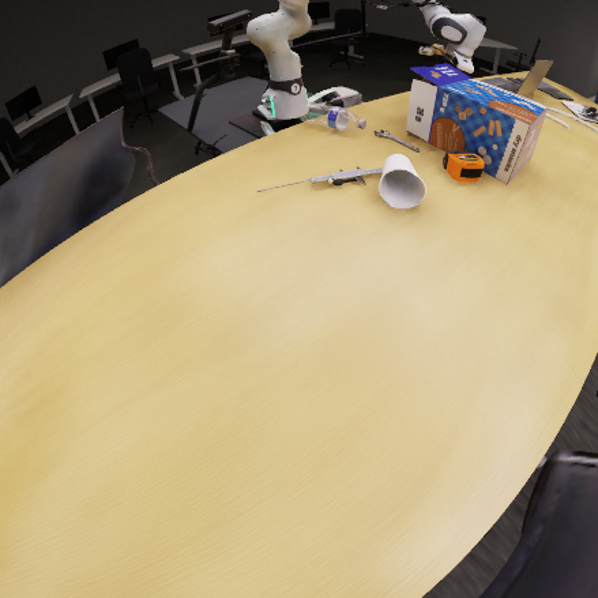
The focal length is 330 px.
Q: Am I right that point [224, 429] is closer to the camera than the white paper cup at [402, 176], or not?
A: yep
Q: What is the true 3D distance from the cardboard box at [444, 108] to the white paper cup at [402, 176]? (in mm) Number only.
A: 215
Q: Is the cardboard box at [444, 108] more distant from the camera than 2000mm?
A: nope
